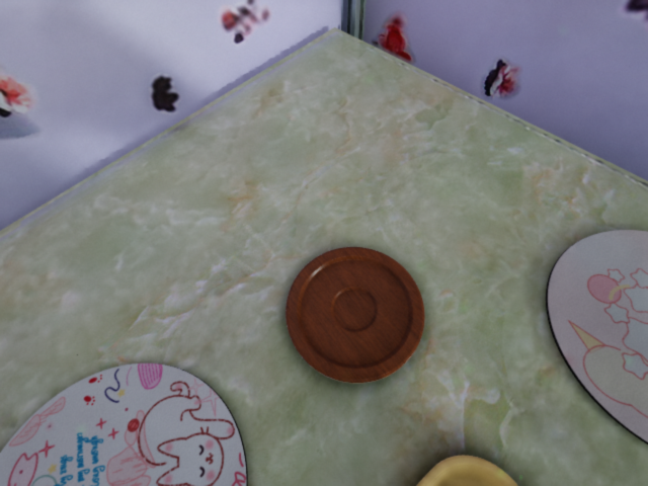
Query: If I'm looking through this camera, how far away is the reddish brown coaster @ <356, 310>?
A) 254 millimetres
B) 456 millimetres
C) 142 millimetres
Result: A
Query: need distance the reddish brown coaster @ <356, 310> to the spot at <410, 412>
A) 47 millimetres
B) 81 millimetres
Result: B
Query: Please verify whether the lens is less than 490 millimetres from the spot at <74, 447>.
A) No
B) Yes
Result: B
